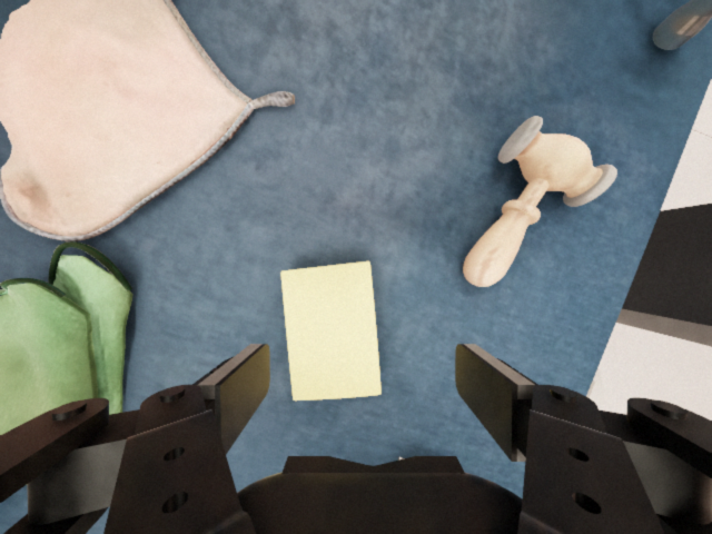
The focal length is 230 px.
1. Give me the depth of the spot at (101, 141).
A: 8.7 cm
B: 16.9 cm
C: 2.3 cm
D: 4.4 cm
B
2. What's the distance from my viewpoint to the wooden mallet at (553, 152)?
A: 8.7 cm
B: 15.9 cm
C: 4.8 cm
B
3. What's the camera's distance to the yellow sponge at (347, 323)?
A: 7.9 cm
B: 3.6 cm
C: 17.2 cm
C
4. Depth estimate for the spot at (16, 31), please.
A: 15.7 cm
B: 9.5 cm
C: 26.0 cm
D: 42.9 cm
A
5. So which is further, the spot at (23, 168) or the spot at (650, 254)?
A: the spot at (650, 254)
B: the spot at (23, 168)
A
6. The spot at (126, 189) — depth?
A: 18.3 cm
B: 33.5 cm
A
